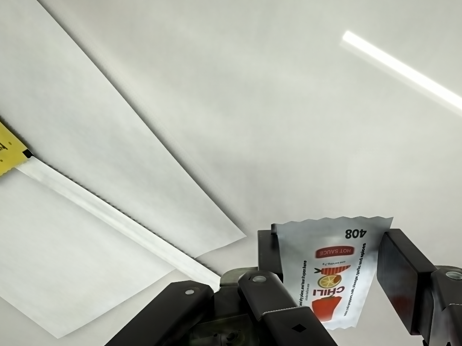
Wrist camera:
left/right shift for the white wrapped stick located at (204, 274): left by 5.6 centimetres
the white wrapped stick located at (204, 274) ahead of fingertips along the approach axis: 9.0 centimetres
